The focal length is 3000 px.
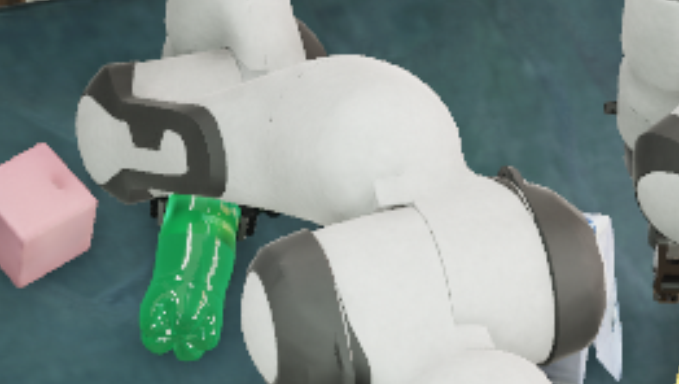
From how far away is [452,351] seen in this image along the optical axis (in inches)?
67.71

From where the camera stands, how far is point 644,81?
6.826ft

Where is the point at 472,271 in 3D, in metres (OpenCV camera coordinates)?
(0.077, 0.046, 1.740)

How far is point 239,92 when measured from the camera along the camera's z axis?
6.343 feet

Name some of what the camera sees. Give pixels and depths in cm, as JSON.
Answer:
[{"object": "green plastic bottle", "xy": [195, 260], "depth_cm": 233.1}, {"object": "pink cube", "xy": [37, 193], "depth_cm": 233.7}]

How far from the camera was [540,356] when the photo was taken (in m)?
1.778

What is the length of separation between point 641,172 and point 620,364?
0.394m

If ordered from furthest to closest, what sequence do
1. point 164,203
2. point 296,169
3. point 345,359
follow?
point 164,203
point 296,169
point 345,359

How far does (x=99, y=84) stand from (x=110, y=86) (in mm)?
16

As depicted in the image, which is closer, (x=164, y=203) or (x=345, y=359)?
(x=345, y=359)

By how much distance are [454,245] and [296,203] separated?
0.155 metres

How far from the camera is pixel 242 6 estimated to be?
211.1cm

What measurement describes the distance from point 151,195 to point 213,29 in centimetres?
12.9

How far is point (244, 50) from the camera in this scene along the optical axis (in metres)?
2.109

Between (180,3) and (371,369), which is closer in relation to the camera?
(371,369)

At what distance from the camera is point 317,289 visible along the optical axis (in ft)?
5.656

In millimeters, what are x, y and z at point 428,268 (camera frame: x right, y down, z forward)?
(52, 44, 1735)

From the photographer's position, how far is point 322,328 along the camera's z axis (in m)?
1.719
